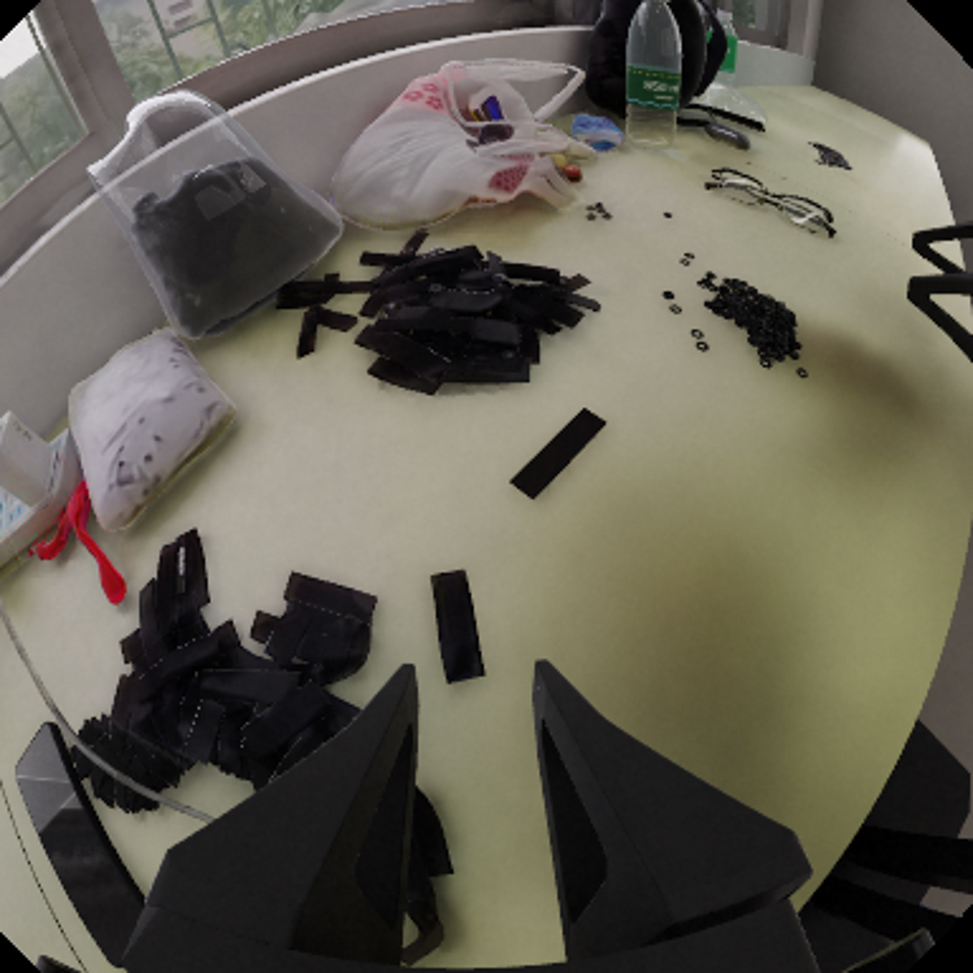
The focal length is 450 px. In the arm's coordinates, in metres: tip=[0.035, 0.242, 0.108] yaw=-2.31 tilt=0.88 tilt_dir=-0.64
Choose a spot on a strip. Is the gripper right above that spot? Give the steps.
Strip: pixel (462, 667)
Spot straight below the gripper: (496, 694)
Gap right in the image: about -0.014 m
Gap up in the image: about 0.011 m
Image right, in the arm's axes = (cos(yaw), sin(yaw)) = (cos(-2.31), sin(-2.31)) = (-0.674, -0.739)
Image up, in the arm's axes = (-sin(yaw), cos(yaw)) = (0.739, -0.674)
Move = gap right * image right + gap up * image up = -0.014 * (-0.674, -0.739) + 0.011 * (0.739, -0.674) = (0.018, 0.003) m
Goal = tip + move = (0.035, 0.242) + (0.018, 0.003) = (0.053, 0.245) m
Distance to move = sqrt(0.018^2 + 0.003^2) = 0.018 m
Lined up (within 0.02 m)? 0.018 < 0.02, so yes
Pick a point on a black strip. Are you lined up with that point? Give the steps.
Black strip: pixel (571, 437)
Spot straight below the gripper: (496, 694)
Gap right in the image: about 0.042 m
Gap up in the image: about 0.117 m
Image right, in the arm's axes = (cos(yaw), sin(yaw)) = (cos(-2.31), sin(-2.31)) = (-0.674, -0.739)
Image up, in the arm's axes = (-sin(yaw), cos(yaw)) = (0.739, -0.674)
Move = gap right * image right + gap up * image up = 0.042 * (-0.674, -0.739) + 0.117 * (0.739, -0.674) = (0.058, -0.110) m
Goal = tip + move = (0.035, 0.242) + (0.058, -0.110) = (0.093, 0.132) m
Distance to move = sqrt(0.058^2 + (-0.110)^2) = 0.124 m
Lined up (within 0.02 m)? 0.124 >= 0.02, so no
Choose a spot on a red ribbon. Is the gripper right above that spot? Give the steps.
Red ribbon: pixel (72, 515)
Spot straight below the gripper: (496, 694)
Gap right in the image: about -0.285 m
Gap up in the image: about 0.090 m
Image right, in the arm's axes = (cos(yaw), sin(yaw)) = (cos(-2.31), sin(-2.31)) = (-0.674, -0.739)
Image up, in the arm's axes = (-sin(yaw), cos(yaw)) = (0.739, -0.674)
Move = gap right * image right + gap up * image up = -0.285 * (-0.674, -0.739) + 0.090 * (0.739, -0.674) = (0.259, 0.150) m
Goal = tip + move = (0.035, 0.242) + (0.259, 0.150) = (0.294, 0.392) m
Distance to move = sqrt(0.259^2 + 0.150^2) = 0.299 m
Lined up (within 0.02 m)? 0.299 >= 0.02, so no
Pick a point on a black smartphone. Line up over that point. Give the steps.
Black smartphone: pixel (49, 751)
Spot straight below the gripper: (496, 694)
Gap right in the image: about -0.269 m
Gap up in the image: about -0.068 m
Image right, in the arm's axes = (cos(yaw), sin(yaw)) = (cos(-2.31), sin(-2.31)) = (-0.674, -0.739)
Image up, in the arm's axes = (-sin(yaw), cos(yaw)) = (0.739, -0.674)
Move = gap right * image right + gap up * image up = -0.269 * (-0.674, -0.739) + (-0.068) * (0.739, -0.674) = (0.131, 0.245) m
Goal = tip + move = (0.035, 0.242) + (0.131, 0.245) = (0.166, 0.487) m
Distance to move = sqrt(0.131^2 + 0.245^2) = 0.278 m
Lined up before moving (within 0.02 m)? 0.278 >= 0.02, so no
